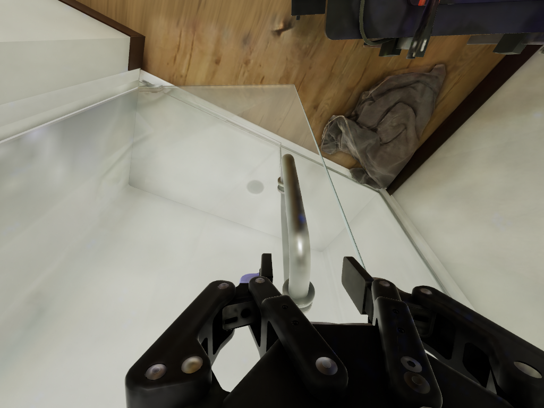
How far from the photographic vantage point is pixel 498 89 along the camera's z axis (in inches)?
40.22

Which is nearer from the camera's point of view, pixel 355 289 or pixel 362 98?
pixel 355 289

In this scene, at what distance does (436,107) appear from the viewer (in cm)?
118.3

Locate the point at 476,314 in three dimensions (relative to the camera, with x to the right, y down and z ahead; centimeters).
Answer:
(8.7, 4.7, 9.5)

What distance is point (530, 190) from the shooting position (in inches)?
31.18

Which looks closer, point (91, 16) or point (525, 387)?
point (525, 387)

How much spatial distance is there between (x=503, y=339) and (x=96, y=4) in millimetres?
1495

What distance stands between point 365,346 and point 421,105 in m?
1.364

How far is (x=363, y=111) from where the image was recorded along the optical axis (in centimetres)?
113.1

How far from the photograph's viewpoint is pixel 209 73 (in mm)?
1096

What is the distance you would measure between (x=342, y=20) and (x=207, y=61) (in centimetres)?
87.4

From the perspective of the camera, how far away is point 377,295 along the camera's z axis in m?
0.107

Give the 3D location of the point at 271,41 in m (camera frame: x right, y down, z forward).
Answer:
(-0.004, -0.743, 1.016)

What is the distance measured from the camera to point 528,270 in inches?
28.56

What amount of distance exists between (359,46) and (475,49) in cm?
53.5

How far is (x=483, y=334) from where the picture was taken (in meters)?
0.085

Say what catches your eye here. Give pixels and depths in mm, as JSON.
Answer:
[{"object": "grey brown towel", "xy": [401, 97], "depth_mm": 1081}, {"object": "loose cord", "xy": [382, 41], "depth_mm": 429}]

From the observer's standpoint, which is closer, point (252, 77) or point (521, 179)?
point (521, 179)
